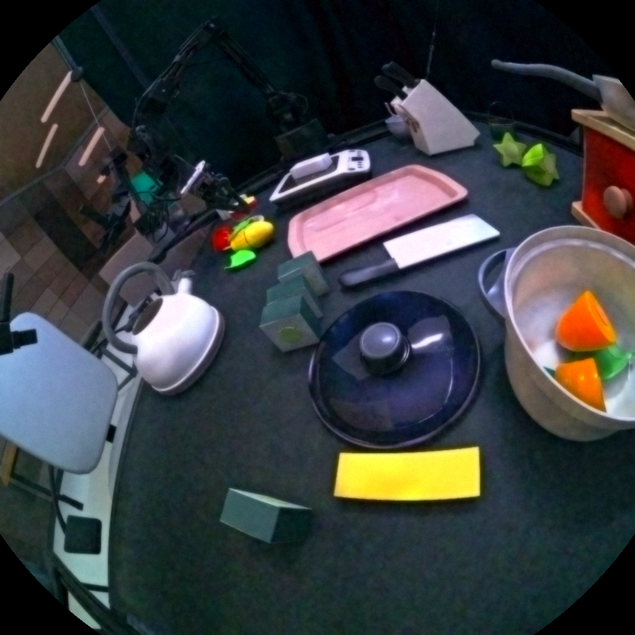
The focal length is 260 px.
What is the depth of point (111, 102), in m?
0.49
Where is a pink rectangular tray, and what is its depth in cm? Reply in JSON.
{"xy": [343, 219], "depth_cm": 32.8}
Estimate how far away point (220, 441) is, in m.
0.19
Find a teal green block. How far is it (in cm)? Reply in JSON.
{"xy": [288, 332], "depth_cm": 20.4}
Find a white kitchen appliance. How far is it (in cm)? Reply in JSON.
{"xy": [357, 161], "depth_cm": 39.7}
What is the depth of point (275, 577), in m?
0.10
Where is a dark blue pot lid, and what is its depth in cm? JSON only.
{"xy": [426, 383], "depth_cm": 14.0}
